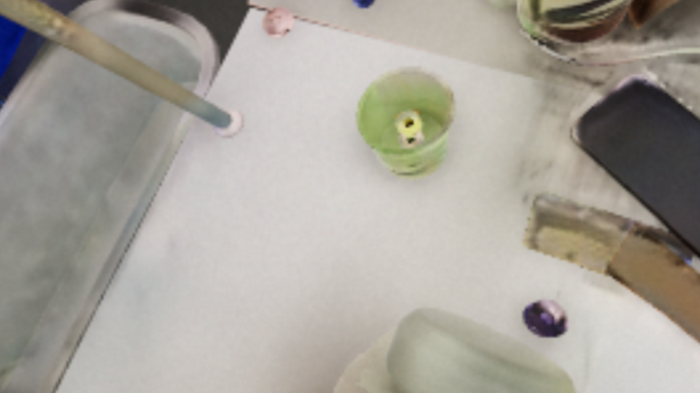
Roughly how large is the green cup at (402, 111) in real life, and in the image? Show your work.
Actual size ≈ 8.9 cm
Endpoints: (373, 82), (447, 156)
Apparent size = √((447 − 373)² + (156 − 82)²) = 105 px
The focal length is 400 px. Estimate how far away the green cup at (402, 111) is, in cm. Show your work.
Depth = focal length × actual size / apparent size = 400 × 8.9 / 105 = 33.9 cm
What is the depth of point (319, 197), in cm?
38.1
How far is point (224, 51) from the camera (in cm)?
134.7
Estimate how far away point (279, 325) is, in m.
0.359
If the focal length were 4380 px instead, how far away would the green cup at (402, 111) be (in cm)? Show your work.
Depth = focal length × actual size / apparent size = 4380 × 8.9 / 105 = 371.3 cm
